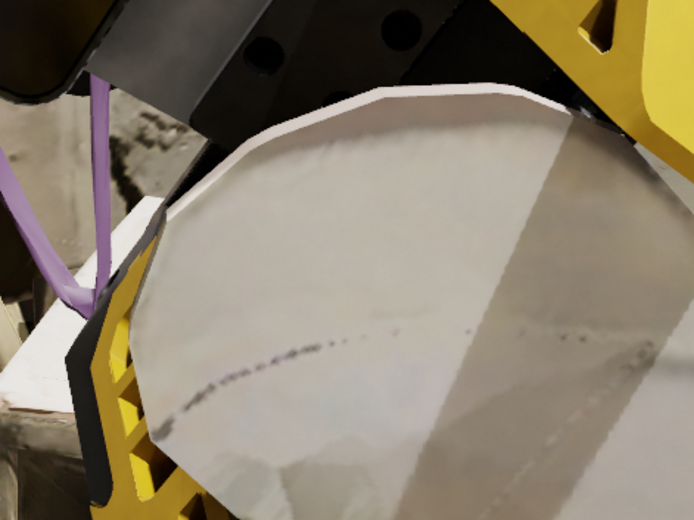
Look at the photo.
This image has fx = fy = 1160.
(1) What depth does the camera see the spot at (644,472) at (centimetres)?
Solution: 12.7
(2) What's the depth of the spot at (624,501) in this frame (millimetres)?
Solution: 129
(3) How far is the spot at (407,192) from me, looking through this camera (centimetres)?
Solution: 11.5
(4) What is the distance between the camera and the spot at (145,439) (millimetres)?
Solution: 153
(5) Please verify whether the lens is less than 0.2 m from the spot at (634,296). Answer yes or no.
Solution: yes
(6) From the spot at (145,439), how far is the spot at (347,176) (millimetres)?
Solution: 57
